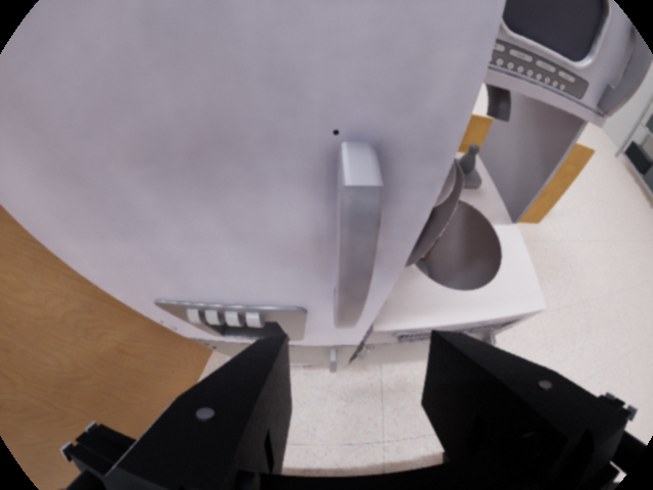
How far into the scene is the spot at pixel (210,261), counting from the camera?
Approximately 127 millimeters.
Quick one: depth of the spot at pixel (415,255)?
Approximately 230 millimeters.
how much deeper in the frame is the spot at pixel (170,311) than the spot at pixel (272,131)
Approximately 139 millimeters.
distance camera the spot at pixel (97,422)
Approximately 263 millimeters.
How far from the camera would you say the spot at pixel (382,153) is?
Approximately 71 millimeters.
